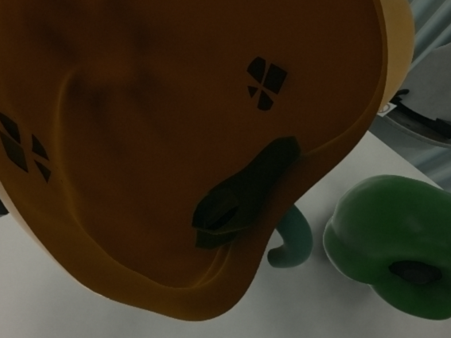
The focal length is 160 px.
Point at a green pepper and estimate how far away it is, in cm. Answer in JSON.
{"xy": [425, 270], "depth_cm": 9.2}
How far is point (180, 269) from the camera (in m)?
0.05
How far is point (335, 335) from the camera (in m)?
0.12
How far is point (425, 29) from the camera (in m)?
0.90
